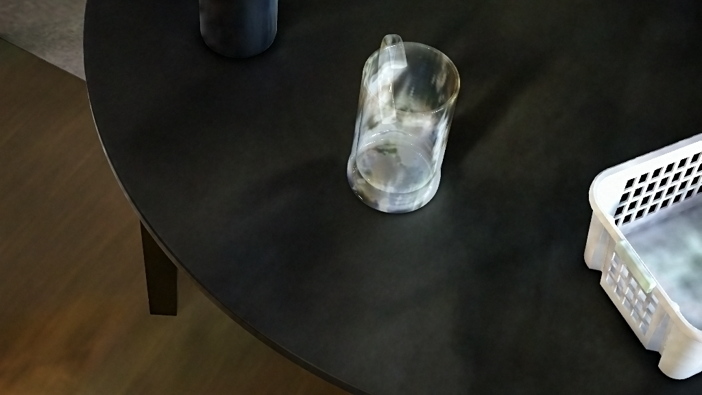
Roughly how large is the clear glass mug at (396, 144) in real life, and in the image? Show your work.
Actual size ≈ 17.4 cm
Endpoints: (383, 211), (418, 43)
Size in pixels = √((418 − 383)² + (211 − 43)²) = 172 px
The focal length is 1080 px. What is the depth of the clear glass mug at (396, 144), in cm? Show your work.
Depth = focal length × actual size ÷ size in pixels = 1080 × 17.4 ÷ 172 = 109.3 cm
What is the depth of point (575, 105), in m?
1.20
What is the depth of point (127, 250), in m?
1.93
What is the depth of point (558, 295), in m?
1.05
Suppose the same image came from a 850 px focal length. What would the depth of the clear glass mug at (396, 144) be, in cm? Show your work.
Depth = focal length × actual size ÷ size in pixels = 850 × 17.4 ÷ 172 = 86.0 cm
